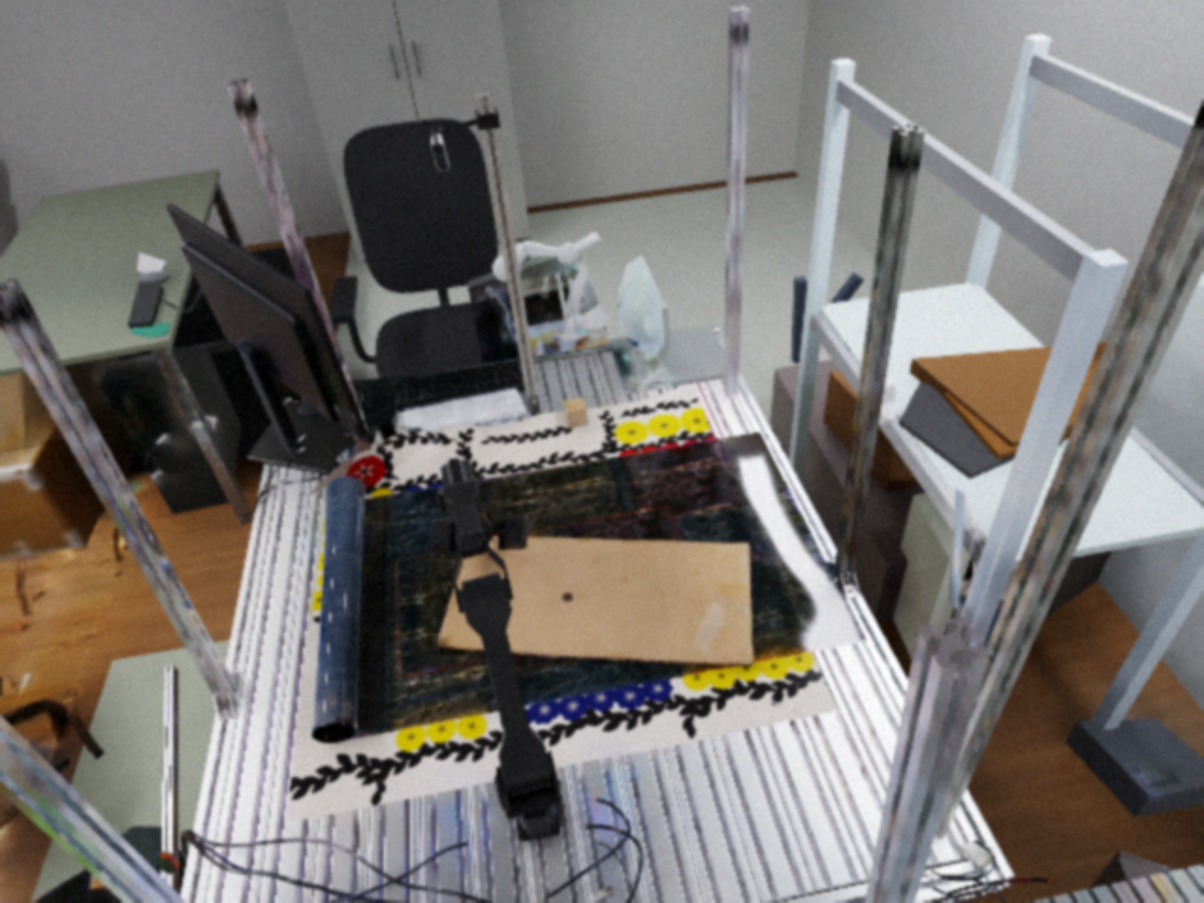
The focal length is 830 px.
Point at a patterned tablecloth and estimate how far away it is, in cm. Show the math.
Position in the image: (569, 717)
Endpoints: (675, 677), (688, 742)
Size in pixels = √((688 - 675)² + (742 - 677)²) = 66 px
Physical size ≈ 11.9 cm
Distance from the camera = focal length × physical size / size in pixels = 830 × 11.9 / 66 = 149.7 cm
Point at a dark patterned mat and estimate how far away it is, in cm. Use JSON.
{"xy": [715, 506], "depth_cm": 176.5}
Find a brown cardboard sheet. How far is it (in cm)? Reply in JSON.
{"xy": [559, 589], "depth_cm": 161.6}
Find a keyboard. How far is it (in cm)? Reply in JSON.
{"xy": [433, 396], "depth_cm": 210.1}
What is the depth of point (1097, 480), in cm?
73.6
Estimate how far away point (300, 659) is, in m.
1.556
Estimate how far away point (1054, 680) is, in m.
2.231
